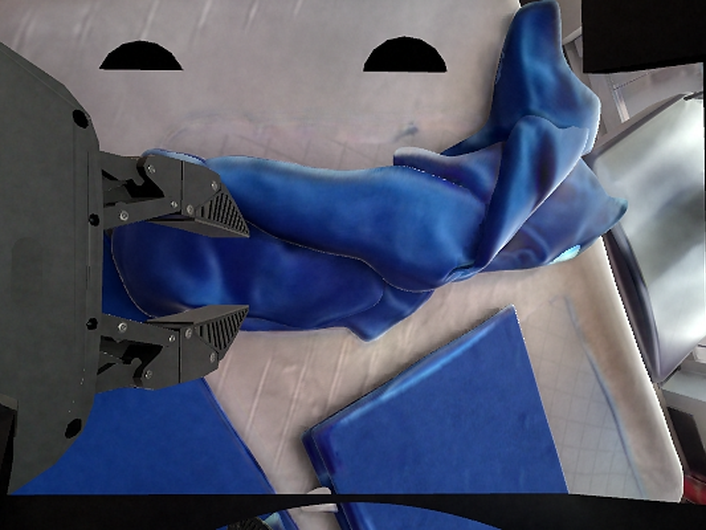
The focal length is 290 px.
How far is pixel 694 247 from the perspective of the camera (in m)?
0.523

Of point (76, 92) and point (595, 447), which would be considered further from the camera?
point (595, 447)

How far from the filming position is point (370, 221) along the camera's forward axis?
23.4 centimetres

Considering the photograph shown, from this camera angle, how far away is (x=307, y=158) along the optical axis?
289 mm

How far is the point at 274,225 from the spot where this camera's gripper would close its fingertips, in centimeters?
4.6

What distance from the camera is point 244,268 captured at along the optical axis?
0.226 metres

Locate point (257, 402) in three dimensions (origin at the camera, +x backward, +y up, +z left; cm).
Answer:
(-27.1, -13.0, 9.1)

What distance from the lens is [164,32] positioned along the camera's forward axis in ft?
0.786

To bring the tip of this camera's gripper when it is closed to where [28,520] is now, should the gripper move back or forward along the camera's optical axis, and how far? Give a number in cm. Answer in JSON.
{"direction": "back", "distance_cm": 18.7}

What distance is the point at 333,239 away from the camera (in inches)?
9.07

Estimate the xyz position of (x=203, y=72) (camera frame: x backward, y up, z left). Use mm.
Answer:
(-254, 172, 134)

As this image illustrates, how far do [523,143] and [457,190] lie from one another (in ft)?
0.327

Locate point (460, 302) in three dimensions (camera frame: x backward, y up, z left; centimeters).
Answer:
(-35.2, -4.5, -12.7)

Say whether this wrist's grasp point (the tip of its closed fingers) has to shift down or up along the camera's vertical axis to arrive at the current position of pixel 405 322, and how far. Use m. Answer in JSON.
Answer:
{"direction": "down", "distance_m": 0.060}

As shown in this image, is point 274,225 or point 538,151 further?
point 538,151

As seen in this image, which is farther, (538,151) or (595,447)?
(595,447)

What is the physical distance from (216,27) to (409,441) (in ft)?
1.452

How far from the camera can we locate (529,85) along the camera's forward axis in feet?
1.118

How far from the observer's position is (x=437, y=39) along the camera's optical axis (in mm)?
342

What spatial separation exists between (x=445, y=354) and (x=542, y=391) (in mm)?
181

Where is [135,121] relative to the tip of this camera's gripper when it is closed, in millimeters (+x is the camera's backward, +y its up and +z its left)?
(-38, 125, 97)

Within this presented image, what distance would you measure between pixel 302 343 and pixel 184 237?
0.475ft

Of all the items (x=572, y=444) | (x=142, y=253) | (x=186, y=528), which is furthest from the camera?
(x=572, y=444)

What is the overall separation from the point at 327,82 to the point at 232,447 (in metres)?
0.363

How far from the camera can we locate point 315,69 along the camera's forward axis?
292mm

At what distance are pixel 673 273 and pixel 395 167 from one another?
1.853 feet

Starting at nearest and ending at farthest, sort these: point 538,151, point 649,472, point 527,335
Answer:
point 538,151
point 527,335
point 649,472
